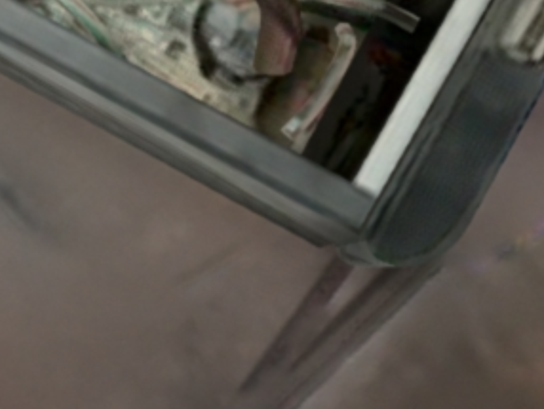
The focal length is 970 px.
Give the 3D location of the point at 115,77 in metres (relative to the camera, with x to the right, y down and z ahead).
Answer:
(-0.028, -0.023, 0.174)

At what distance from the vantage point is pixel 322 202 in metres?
0.175

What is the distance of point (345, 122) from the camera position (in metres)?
0.235

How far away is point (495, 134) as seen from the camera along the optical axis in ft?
0.600

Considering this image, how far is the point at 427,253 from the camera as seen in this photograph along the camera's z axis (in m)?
0.180

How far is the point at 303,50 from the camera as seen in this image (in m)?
0.224

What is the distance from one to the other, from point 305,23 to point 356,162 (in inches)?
1.38

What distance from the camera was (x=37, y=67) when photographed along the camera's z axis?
18.5 centimetres

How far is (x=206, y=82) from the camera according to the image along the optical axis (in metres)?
0.222

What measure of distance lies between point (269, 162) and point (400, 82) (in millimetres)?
72

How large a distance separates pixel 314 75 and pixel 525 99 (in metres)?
0.055

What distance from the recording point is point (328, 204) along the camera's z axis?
0.575ft

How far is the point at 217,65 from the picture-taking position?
0.223m

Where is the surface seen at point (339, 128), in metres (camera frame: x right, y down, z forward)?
(0.016, -0.018, 0.235)

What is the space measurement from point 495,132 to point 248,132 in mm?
45

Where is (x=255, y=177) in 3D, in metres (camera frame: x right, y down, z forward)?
(-0.003, -0.005, 0.176)

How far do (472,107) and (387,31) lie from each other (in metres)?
0.060
